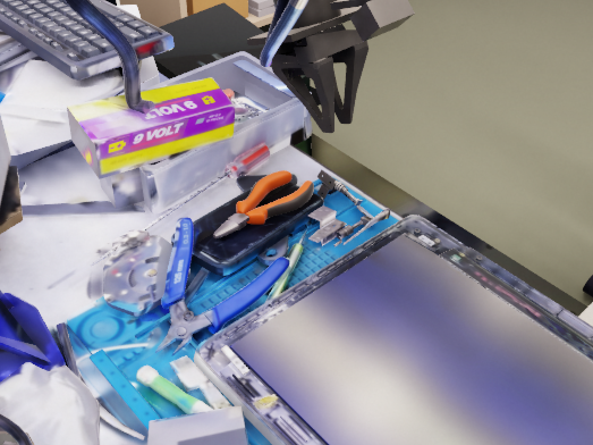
the orange pliers located at <277, 207> depth (from camera)	0.620 metres
the roundish grey hardware located at <144, 269> depth (from camera)	0.583 metres
the blue handled cutters located at <226, 311> depth (from camera)	0.544 metres
the spot at pixel <364, 333> depth (from camera)	0.534 metres
the spot at pixel <486, 162> depth (from camera)	2.035 metres
the spot at pixel <13, 350> depth (from camera)	0.455 metres
